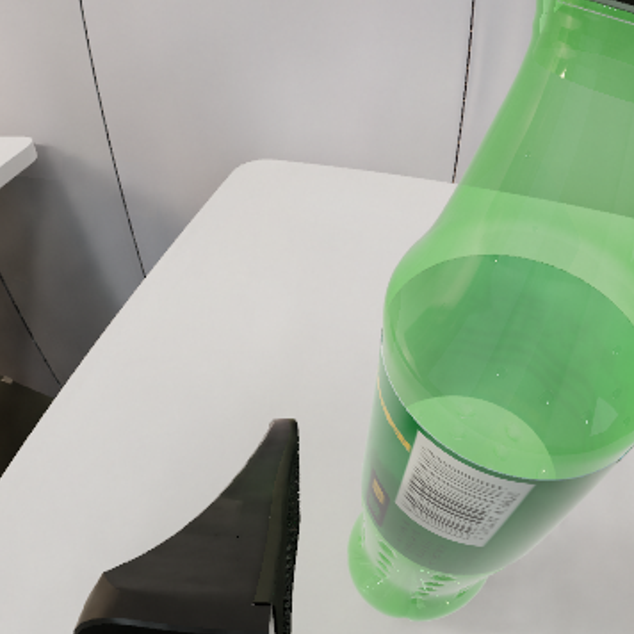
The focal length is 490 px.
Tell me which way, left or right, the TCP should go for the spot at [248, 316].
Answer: left
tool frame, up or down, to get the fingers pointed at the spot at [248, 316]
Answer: down
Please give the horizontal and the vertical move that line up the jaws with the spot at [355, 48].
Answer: left by 0.2 in; up by 5.9 in
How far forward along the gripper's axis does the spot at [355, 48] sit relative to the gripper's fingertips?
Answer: 13.4 in
